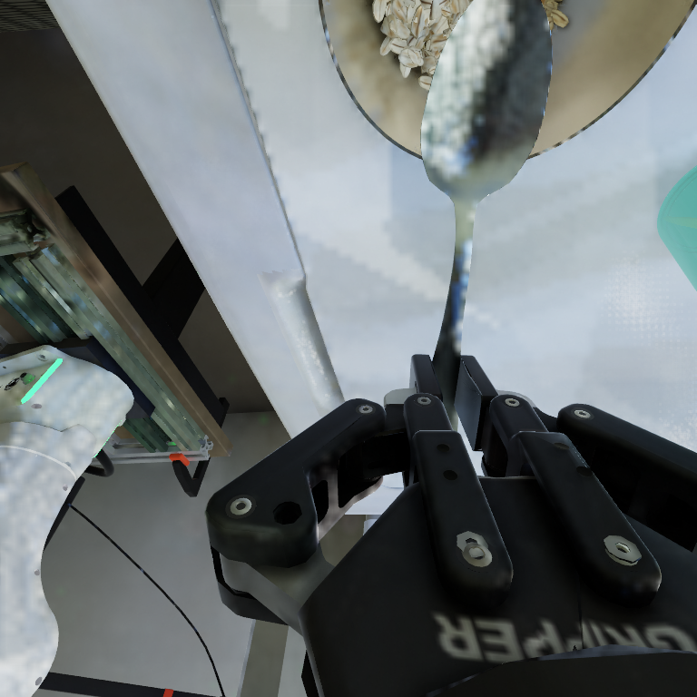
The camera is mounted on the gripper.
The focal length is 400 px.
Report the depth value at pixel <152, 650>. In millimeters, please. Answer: 1346 millimeters
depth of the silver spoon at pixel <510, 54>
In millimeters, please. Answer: 113 millimeters
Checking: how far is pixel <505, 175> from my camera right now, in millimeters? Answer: 133 millimeters
